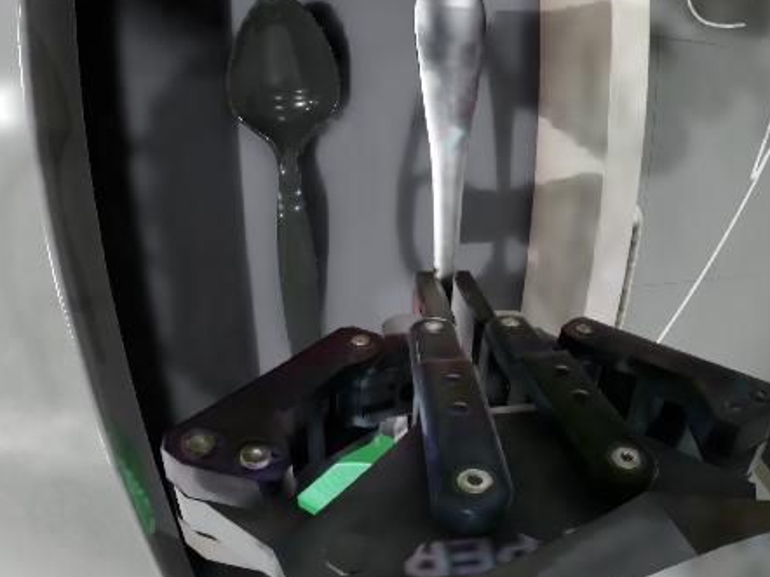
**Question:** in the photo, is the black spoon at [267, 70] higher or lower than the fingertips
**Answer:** Higher.

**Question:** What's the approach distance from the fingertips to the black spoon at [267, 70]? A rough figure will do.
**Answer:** Around 11 centimetres.

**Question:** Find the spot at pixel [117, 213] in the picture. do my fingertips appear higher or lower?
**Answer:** Lower.

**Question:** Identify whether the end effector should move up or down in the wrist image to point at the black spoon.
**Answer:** Up.

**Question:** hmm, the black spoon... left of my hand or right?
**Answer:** Left.

